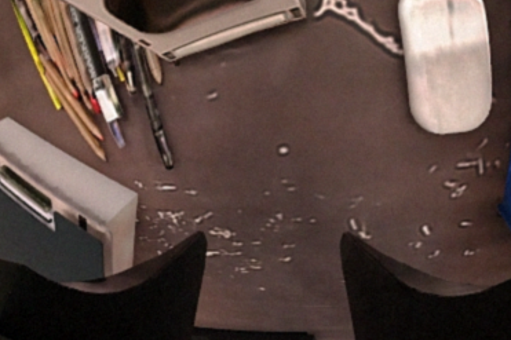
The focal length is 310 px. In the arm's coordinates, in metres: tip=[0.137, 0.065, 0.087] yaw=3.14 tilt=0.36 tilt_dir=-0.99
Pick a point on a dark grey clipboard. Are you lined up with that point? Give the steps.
Dark grey clipboard: at (59, 262)
Going straight down, the gripper lands at: (303, 143)
Error right in the picture ≈ -0.239 m
Error up in the picture ≈ -0.120 m
Picture right, in the arm's axes = (cos(yaw), sin(yaw)) = (cos(3.14), sin(3.14)) = (-1.000, 0.002)
Picture up, in the arm's axes = (-sin(yaw), cos(yaw)) = (-0.002, -1.000)
Move = error right * picture right + error up * picture up = -0.239 * (-1.000, 0.002) + (-0.120) * (-0.002, -1.000) = (0.239, 0.120) m
Goal = tip + move = (0.137, 0.065) + (0.239, 0.120) = (0.376, 0.185) m
Distance to move = sqrt(0.239^2 + 0.120^2) = 0.267 m
Lined up (within 0.02 m)? 0.267 >= 0.02, so no
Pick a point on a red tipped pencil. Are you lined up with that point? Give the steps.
Red tipped pencil: at (79, 106)
Going straight down, the gripper lands at: (303, 143)
Error right in the picture ≈ -0.220 m
Error up in the picture ≈ 0.025 m
Picture right, in the arm's axes = (cos(yaw), sin(yaw)) = (cos(3.14), sin(3.14)) = (-1.000, 0.002)
Picture up, in the arm's axes = (-sin(yaw), cos(yaw)) = (-0.002, -1.000)
Move = error right * picture right + error up * picture up = -0.220 * (-1.000, 0.002) + 0.025 * (-0.002, -1.000) = (0.220, -0.025) m
Goal = tip + move = (0.137, 0.065) + (0.220, -0.025) = (0.357, 0.040) m
Distance to move = sqrt(0.220^2 + (-0.025)^2) = 0.221 m
Lined up (within 0.02 m)? 0.221 >= 0.02, so no
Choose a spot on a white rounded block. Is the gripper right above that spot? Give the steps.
White rounded block: at (446, 8)
Going straight down, the gripper lands at: (303, 143)
Error right in the picture ≈ 0.089 m
Error up in the picture ≈ 0.108 m
Picture right, in the arm's axes = (cos(yaw), sin(yaw)) = (cos(3.14), sin(3.14)) = (-1.000, 0.002)
Picture up, in the arm's axes = (-sin(yaw), cos(yaw)) = (-0.002, -1.000)
Move = error right * picture right + error up * picture up = 0.089 * (-1.000, 0.002) + 0.108 * (-0.002, -1.000) = (-0.089, -0.108) m
Goal = tip + move = (0.137, 0.065) + (-0.089, -0.108) = (0.048, -0.043) m
Distance to move = sqrt((-0.089)^2 + (-0.108)^2) = 0.140 m
Lined up (within 0.02 m)? 0.140 >= 0.02, so no
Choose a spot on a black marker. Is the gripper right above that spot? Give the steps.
Black marker: at (97, 66)
Going straight down, the gripper lands at: (303, 143)
Error right in the picture ≈ -0.175 m
Error up in the picture ≈ 0.064 m
Picture right, in the arm's axes = (cos(yaw), sin(yaw)) = (cos(3.14), sin(3.14)) = (-1.000, 0.002)
Picture up, in the arm's axes = (-sin(yaw), cos(yaw)) = (-0.002, -1.000)
Move = error right * picture right + error up * picture up = -0.175 * (-1.000, 0.002) + 0.064 * (-0.002, -1.000) = (0.175, -0.064) m
Goal = tip + move = (0.137, 0.065) + (0.175, -0.064) = (0.312, 0.001) m
Distance to move = sqrt(0.175^2 + (-0.064)^2) = 0.186 m
Lined up (within 0.02 m)? 0.186 >= 0.02, so no
